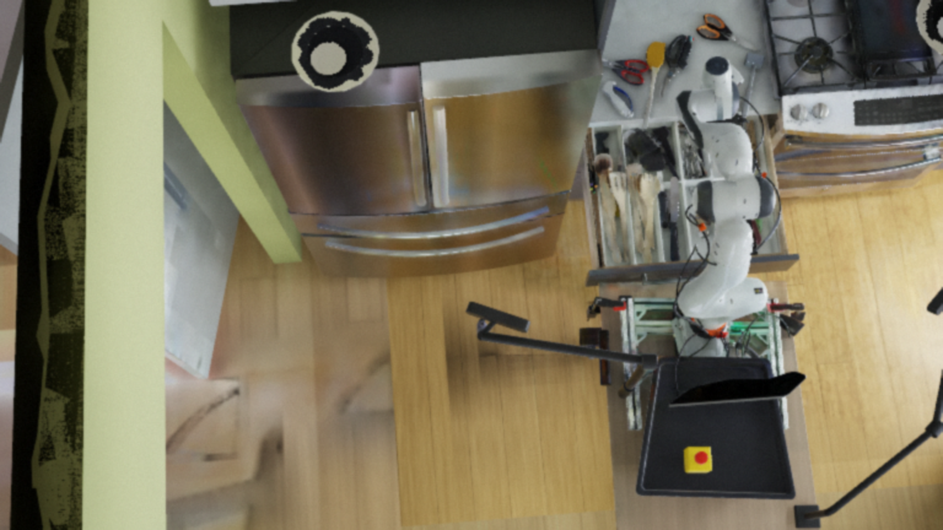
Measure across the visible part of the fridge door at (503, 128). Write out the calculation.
True size: about 44.5 cm
Edges: (427, 135), (589, 122)
Apparent size = sqrt((589 - 427)^2 + (135 - 122)^2) = 163 px
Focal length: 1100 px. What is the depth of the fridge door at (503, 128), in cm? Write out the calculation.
Distance = focal length * true size / apparent size = 1100 * 44.5 / 163 = 300.3 cm
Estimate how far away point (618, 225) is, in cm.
365.6
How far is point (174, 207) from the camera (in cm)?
359.0
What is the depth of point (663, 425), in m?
3.281
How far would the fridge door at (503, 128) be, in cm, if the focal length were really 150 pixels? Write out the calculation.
Distance = focal length * true size / apparent size = 150 * 44.5 / 163 = 41.0 cm
